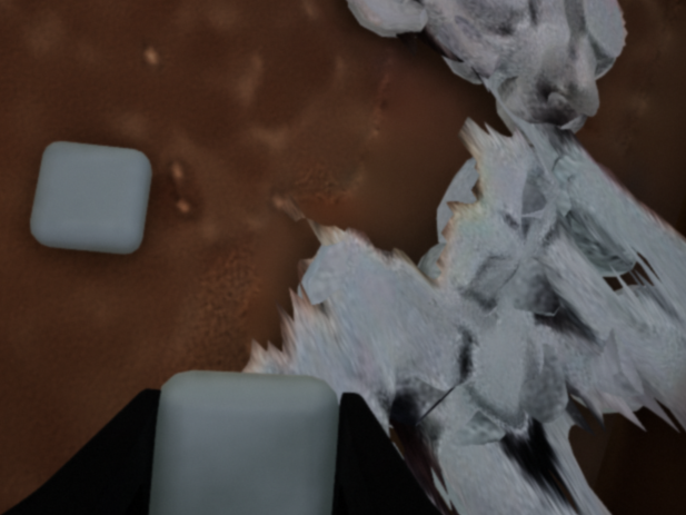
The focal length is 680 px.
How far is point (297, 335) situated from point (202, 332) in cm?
3.4

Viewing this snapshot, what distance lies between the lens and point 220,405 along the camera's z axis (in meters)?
0.107

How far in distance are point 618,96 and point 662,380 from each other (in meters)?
0.108

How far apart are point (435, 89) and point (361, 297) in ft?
0.266

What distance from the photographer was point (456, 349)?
6.99 inches

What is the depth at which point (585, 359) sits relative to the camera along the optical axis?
0.604ft

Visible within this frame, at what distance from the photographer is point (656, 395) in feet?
0.551

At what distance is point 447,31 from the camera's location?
21.4 centimetres

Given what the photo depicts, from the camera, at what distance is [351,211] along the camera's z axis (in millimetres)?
209

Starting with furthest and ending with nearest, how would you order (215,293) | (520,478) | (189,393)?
(215,293), (520,478), (189,393)

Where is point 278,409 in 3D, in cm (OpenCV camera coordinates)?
(-1.0, 2.4, 10.7)

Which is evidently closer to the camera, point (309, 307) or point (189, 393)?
point (189, 393)

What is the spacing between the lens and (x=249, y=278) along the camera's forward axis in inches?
7.86

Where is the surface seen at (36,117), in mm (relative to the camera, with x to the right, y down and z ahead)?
(-92, -42, 203)

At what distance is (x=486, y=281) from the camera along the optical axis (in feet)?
0.586

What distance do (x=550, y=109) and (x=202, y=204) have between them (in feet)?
0.360

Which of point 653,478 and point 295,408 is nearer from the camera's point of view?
point 295,408
